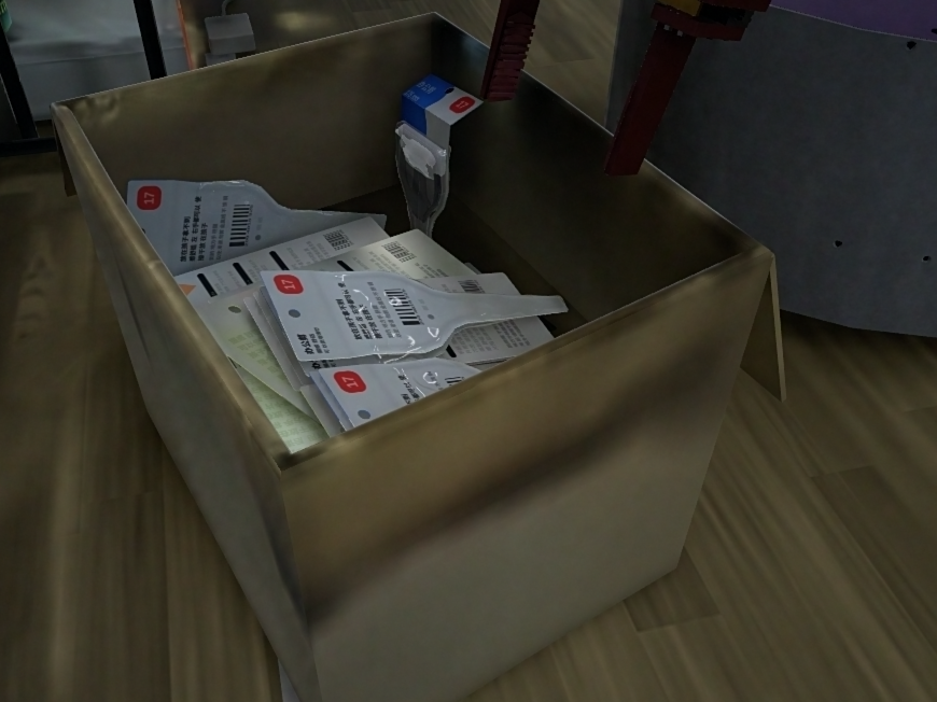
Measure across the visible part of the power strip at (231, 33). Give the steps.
Actual span ≈ 6.6 cm
Edge pixels: (207, 37), (253, 31)
Apparent span = √((253 - 207)² + (37 - 31)²) = 46 px
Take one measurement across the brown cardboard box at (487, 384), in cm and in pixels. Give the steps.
Actual span ≈ 47.0 cm
Edge pixels: (309, 41), (604, 610)
Apparent span = √((604 - 309)² + (610 - 41)²) = 641 px
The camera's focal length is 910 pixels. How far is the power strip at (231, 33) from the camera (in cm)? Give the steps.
Depth = focal length · actual span / apparent span = 910 · 6.6 / 46 = 130.6 cm
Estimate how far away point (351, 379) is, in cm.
55.5
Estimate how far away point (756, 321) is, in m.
0.56
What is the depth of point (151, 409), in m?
0.77
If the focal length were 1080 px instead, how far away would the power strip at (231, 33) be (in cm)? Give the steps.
Depth = focal length · actual span / apparent span = 1080 · 6.6 / 46 = 155.0 cm
